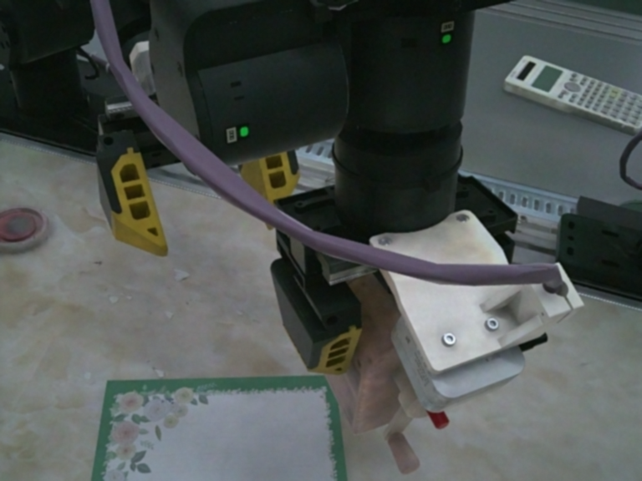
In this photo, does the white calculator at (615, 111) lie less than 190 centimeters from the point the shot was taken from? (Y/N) Y.
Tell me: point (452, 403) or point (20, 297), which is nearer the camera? Point (452, 403) is in front.
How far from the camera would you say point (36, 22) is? Point (36, 22) sits about 58.0 centimeters away.
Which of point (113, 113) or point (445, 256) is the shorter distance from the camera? Looks like point (445, 256).
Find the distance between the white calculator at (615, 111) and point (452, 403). Roughly 61.6 centimeters in a straight line.
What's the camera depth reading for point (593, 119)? The camera is 78.6 centimeters from point (593, 119).
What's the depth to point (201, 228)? Estimated at 61.7 centimeters.
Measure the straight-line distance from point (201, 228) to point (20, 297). Looks like 15.9 centimeters.
